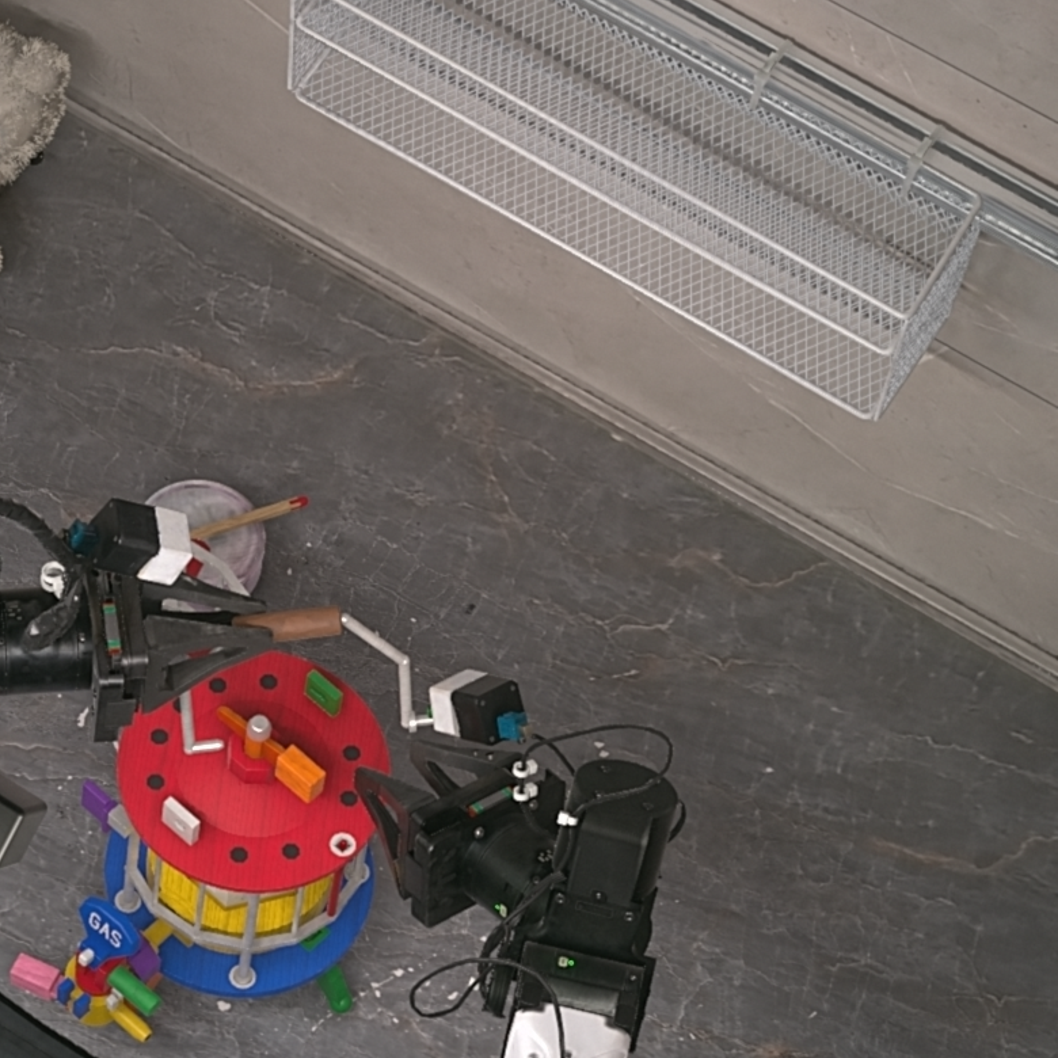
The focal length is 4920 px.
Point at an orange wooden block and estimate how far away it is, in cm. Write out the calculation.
Position in the image: (312, 783)
Edge pixels: (264, 742), (320, 791)
Apparent span = √((320 − 264)² + (791 − 742)²) = 74 px
True span ≈ 4.5 cm
Distance from the camera = focal length × true span / apparent span = 4920 × 4.5 / 74 = 299.2 cm
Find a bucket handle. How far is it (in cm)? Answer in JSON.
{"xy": [304, 625], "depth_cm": 272.6}
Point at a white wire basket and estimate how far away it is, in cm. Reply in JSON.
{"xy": [947, 278], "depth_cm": 293.1}
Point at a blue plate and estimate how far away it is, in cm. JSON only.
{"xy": [118, 931], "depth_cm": 292.4}
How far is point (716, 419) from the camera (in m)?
3.303
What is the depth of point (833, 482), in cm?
328.1
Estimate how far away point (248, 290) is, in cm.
335.1
